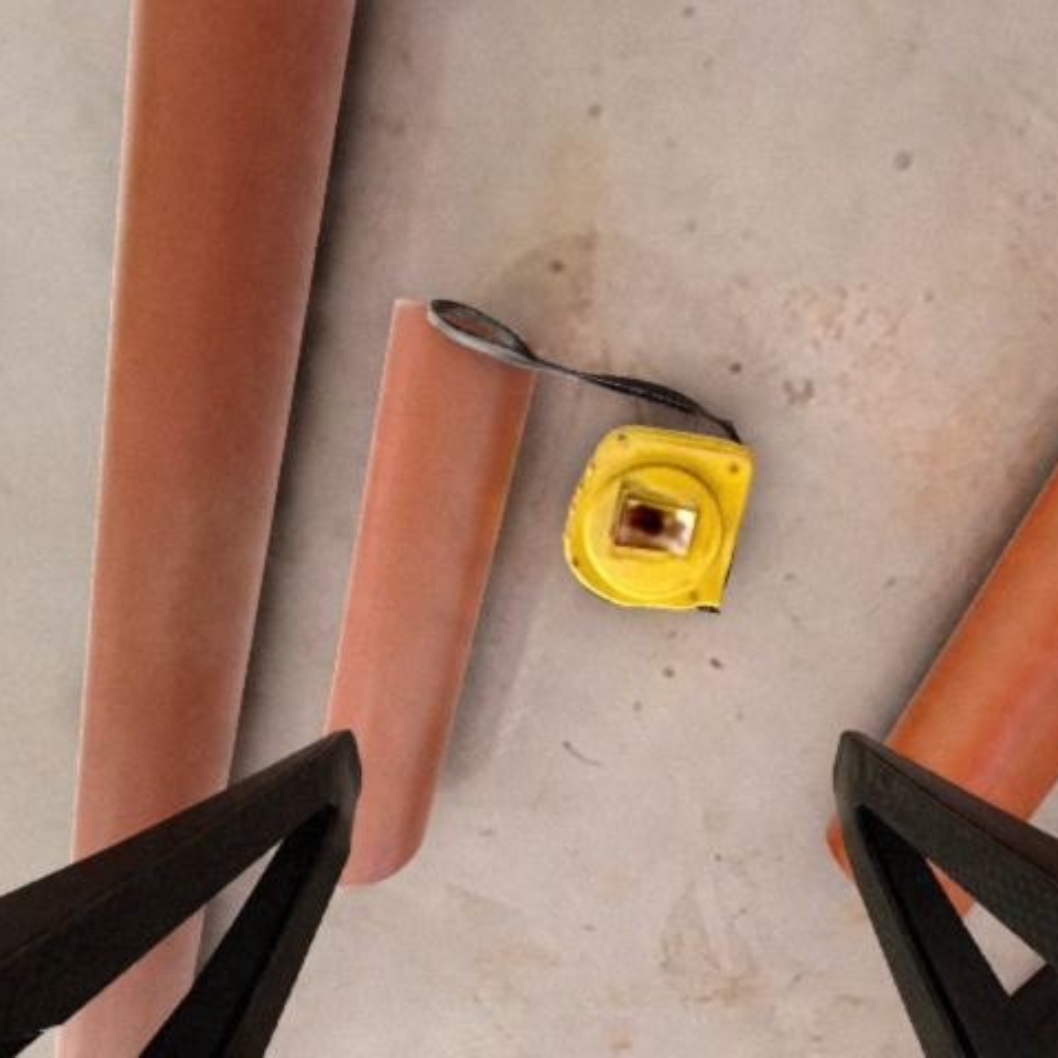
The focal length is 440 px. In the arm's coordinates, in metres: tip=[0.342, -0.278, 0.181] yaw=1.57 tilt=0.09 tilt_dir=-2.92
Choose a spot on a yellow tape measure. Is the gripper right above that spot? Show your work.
Yellow tape measure: pixel (642, 492)
Spot straight below the gripper: (599, 579)
Error right in the image: about 0.017 m
Error up in the image: about 0.038 m
Image right, in the arm's axes = (cos(yaw), sin(yaw)) = (cos(1.57), sin(1.57)) = (0.001, 1.000)
Image up, in the arm's axes = (-sin(yaw), cos(yaw)) = (-1.000, 0.001)
Move = error right * image right + error up * image up = 0.017 * (0.001, 1.000) + 0.038 * (-1.000, 0.001) = (-0.038, 0.017) m
New position = tip + move = (0.342, -0.278) + (-0.038, 0.017) = (0.304, -0.261) m
Length of the move = sqrt((-0.038)^2 + 0.017^2) = 0.042 m
Lined up (within 0.02 m)? 0.042 >= 0.02, so no
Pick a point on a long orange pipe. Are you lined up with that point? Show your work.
Long orange pipe: pixel (208, 333)
Spot straight below the gripper: (599, 579)
Error right in the image: about -0.140 m
Error up in the image: about 0.097 m
Image right, in the arm's axes = (cos(yaw), sin(yaw)) = (cos(1.57), sin(1.57)) = (0.001, 1.000)
Image up, in the arm's axes = (-sin(yaw), cos(yaw)) = (-1.000, 0.001)
Move = error right * image right + error up * image up = -0.140 * (0.001, 1.000) + 0.097 * (-1.000, 0.001) = (-0.097, -0.140) m
New position = tip + move = (0.342, -0.278) + (-0.097, -0.140) = (0.245, -0.418) m
Length of the move = sqrt((-0.097)^2 + (-0.140)^2) = 0.170 m
Lined up (within 0.02 m)? 0.170 >= 0.02, so no
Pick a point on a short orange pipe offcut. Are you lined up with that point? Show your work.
Short orange pipe offcut: pixel (397, 600)
Spot straight below the gripper: (599, 579)
Error right in the image: about -0.080 m
Error up in the image: about -0.002 m
Image right, in the arm's axes = (cos(yaw), sin(yaw)) = (cos(1.57), sin(1.57)) = (0.001, 1.000)
Image up, in the arm's axes = (-sin(yaw), cos(yaw)) = (-1.000, 0.001)
Move = error right * image right + error up * image up = -0.080 * (0.001, 1.000) + (-0.002) * (-1.000, 0.001) = (0.002, -0.080) m
New position = tip + move = (0.342, -0.278) + (0.002, -0.080) = (0.344, -0.358) m
Length of the move = sqrt(0.002^2 + (-0.080)^2) = 0.080 m
Lined up (within 0.02 m)? 0.080 >= 0.02, so no
